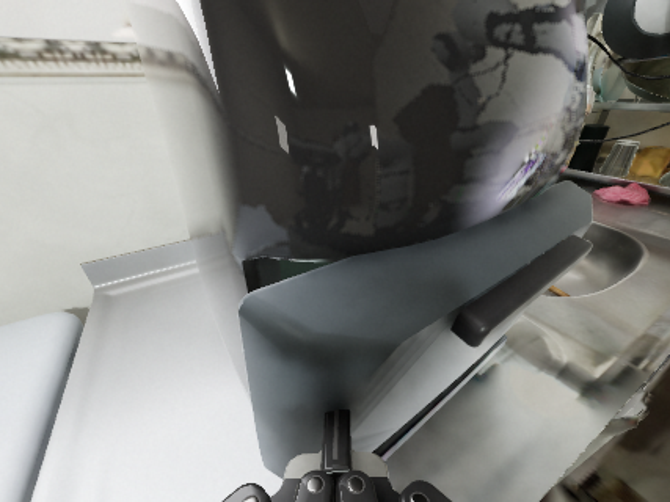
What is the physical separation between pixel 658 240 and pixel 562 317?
421 millimetres

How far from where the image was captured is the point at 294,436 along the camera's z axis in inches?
5.23

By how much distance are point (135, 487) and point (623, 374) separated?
512 mm

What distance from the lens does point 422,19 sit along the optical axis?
0.343 feet

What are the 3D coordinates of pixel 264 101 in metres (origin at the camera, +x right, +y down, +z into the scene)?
(-0.024, -0.052, 0.096)

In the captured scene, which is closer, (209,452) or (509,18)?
(509,18)

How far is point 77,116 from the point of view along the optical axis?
37.8 cm

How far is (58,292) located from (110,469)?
1.104ft

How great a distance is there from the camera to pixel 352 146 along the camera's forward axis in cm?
10.2

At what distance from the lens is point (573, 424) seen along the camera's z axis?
26.8 centimetres

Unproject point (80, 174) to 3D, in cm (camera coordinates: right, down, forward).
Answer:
(-36.0, -10.9, 40.5)

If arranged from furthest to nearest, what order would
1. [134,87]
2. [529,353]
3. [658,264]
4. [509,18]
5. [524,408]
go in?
[658,264]
[134,87]
[529,353]
[524,408]
[509,18]

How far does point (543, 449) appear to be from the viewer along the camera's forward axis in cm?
25.1

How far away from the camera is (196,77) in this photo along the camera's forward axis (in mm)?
107

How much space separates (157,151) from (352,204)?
1.469 feet

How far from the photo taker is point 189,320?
1.370 feet
